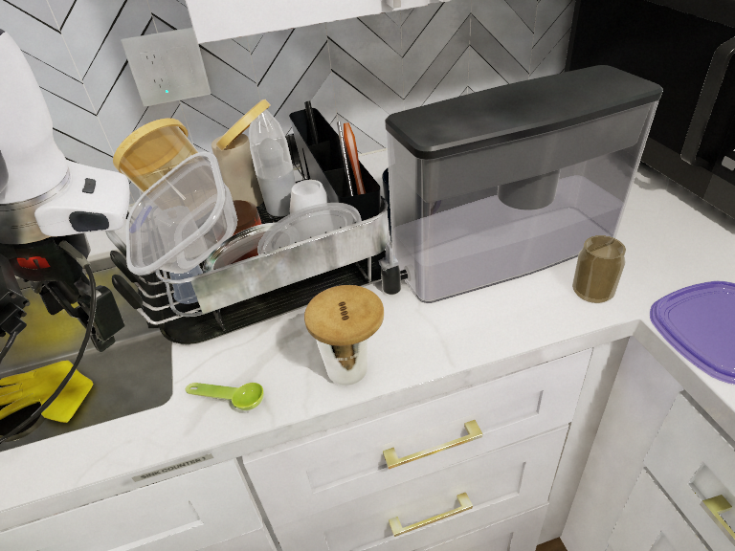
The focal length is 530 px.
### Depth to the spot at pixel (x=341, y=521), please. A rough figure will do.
86 centimetres

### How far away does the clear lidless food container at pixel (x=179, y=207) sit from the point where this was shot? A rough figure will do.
70 centimetres

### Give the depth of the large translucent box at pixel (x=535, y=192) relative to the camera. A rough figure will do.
71 centimetres

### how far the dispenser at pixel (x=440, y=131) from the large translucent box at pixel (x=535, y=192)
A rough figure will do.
17 centimetres

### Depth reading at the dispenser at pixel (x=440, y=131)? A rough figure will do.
64 centimetres

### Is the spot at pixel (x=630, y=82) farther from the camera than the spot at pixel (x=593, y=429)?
Nope

